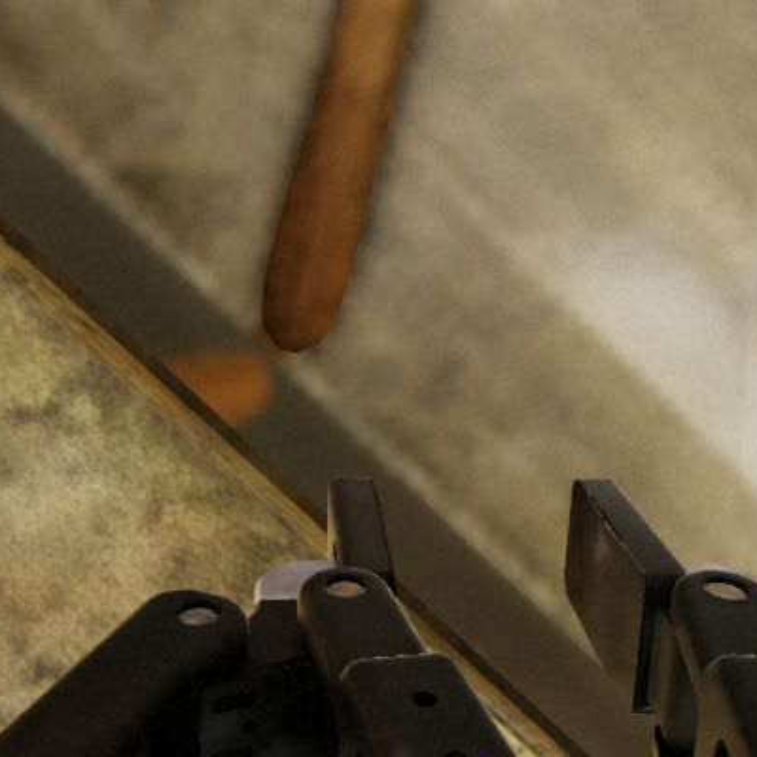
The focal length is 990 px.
Along the line the hand is pointing, how far ahead of the fingertips does the wooden spatula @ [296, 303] lie?
Answer: 188 mm.
Compute the x-y correction (tool frame, no approach) needed to point the gripper at point [345, 40].
Answer: Left 13 mm / up 87 mm.
Does the wooden spatula lie on the left-hand or right-hand side of the gripper?
Answer: Left.
Please say if point [500, 315] is on the left or right of the tool.
Answer: Right.
How much approach distance remains between the fingertips and point [500, 315]?
Answer: 196 mm.
